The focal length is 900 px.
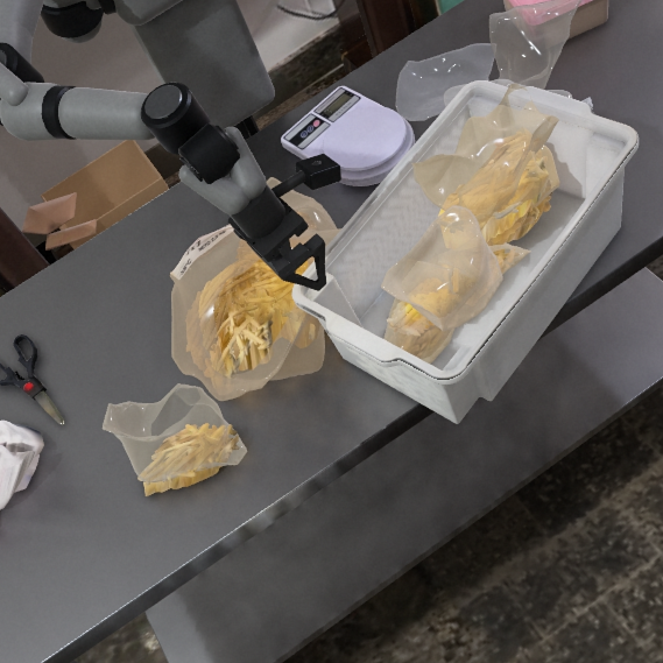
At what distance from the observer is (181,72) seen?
1494 mm

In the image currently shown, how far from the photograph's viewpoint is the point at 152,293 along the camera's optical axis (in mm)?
1466

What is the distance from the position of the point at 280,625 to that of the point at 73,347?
70.4 centimetres

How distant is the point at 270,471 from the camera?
1.223m

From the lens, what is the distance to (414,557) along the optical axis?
176.0 cm

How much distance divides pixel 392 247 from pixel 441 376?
0.311 m

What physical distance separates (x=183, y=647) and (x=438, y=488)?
1.963ft

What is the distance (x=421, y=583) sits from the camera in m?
1.960

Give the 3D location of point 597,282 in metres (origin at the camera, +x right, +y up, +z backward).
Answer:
(0.367, 0.068, -1.245)

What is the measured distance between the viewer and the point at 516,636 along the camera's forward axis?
1845 mm

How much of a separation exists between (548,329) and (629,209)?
21.7 centimetres

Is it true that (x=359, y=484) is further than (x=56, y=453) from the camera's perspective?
Yes

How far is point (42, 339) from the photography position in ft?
4.845

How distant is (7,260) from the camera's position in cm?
238.0

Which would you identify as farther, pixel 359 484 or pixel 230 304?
pixel 359 484

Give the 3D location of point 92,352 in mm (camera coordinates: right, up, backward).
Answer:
(-380, -33, -1431)

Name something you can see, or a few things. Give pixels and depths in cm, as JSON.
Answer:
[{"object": "white cloth", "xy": [7, 448], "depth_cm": 131.9}]

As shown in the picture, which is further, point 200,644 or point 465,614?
point 465,614
